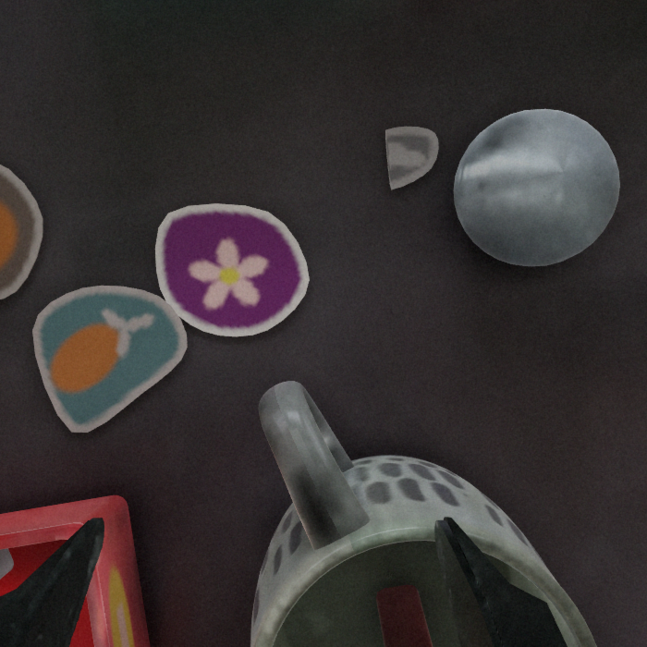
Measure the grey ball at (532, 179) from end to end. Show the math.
True size ≈ 5.4 cm
Endpoints: (502, 118), (571, 256)
Size in the image = √((571 - 502)² + (256 - 118)²) = 154 px
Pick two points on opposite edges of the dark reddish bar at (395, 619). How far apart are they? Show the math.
True size ≈ 1.6 cm
Endpoints: (379, 622), (424, 614)
Size in the image = √((424 - 379)² + (622 - 614)²) = 46 px
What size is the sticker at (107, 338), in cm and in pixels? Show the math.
True size ≈ 6.1 cm
Endpoints: (45, 388), (160, 297)
Size in the image = √((160 - 45)² + (388 - 297)²) = 147 px
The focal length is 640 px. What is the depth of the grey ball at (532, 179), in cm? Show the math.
Depth = focal length × true size / size in the image = 640 × 5.4 / 154 = 22.4 cm
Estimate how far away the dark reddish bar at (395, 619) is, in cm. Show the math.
Depth = focal length × true size / size in the image = 640 × 1.6 / 46 = 22.3 cm
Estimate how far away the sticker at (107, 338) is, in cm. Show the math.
Depth = focal length × true size / size in the image = 640 × 6.1 / 147 = 26.6 cm
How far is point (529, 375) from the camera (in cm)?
25.8
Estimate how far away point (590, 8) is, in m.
0.262
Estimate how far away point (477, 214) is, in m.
0.221
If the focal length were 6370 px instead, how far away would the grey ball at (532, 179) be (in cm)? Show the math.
Depth = focal length × true size / size in the image = 6370 × 5.4 / 154 = 223.4 cm
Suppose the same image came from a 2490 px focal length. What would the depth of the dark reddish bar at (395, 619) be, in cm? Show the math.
Depth = focal length × true size / size in the image = 2490 × 1.6 / 46 = 86.6 cm
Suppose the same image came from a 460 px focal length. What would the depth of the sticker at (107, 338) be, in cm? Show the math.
Depth = focal length × true size / size in the image = 460 × 6.1 / 147 = 19.1 cm
